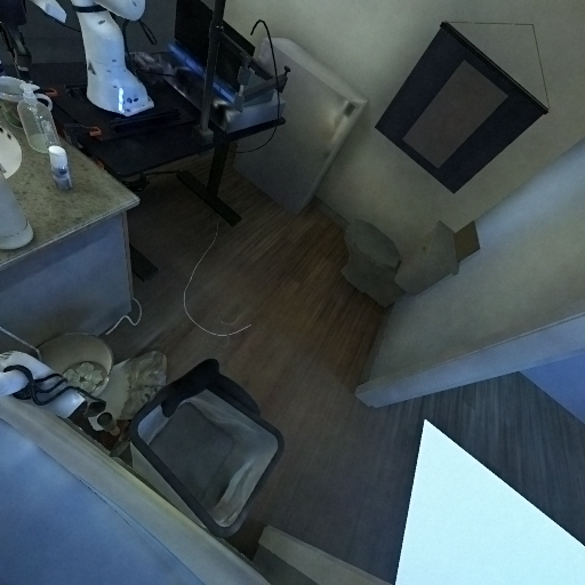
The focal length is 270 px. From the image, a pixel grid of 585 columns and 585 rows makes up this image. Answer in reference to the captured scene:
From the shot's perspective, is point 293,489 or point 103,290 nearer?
point 103,290

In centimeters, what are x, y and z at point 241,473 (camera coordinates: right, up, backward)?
(-17.1, -60.9, -91.5)

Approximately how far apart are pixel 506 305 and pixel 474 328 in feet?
0.526

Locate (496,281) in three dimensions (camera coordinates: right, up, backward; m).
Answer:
(1.021, 0.054, -1.361)

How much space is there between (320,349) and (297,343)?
0.576 ft

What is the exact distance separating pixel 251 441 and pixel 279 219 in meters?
1.811

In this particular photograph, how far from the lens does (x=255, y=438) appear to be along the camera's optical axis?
1.012m

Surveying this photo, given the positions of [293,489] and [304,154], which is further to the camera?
[304,154]

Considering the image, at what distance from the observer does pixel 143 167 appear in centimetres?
98.5

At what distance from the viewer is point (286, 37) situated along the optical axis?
6.438 ft

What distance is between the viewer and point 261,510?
1297 mm

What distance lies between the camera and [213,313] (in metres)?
1.694

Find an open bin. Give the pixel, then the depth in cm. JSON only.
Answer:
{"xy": [171, 445], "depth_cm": 104.3}

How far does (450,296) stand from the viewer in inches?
64.48

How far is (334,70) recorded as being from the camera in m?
1.947

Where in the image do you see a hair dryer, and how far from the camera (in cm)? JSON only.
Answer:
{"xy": [48, 389], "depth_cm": 55.5}

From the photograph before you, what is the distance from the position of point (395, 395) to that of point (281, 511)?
85.1 cm

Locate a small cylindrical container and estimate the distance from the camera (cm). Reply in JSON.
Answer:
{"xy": [58, 175], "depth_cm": 76.6}

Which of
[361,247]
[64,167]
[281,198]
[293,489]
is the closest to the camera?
[64,167]

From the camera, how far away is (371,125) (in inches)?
80.45
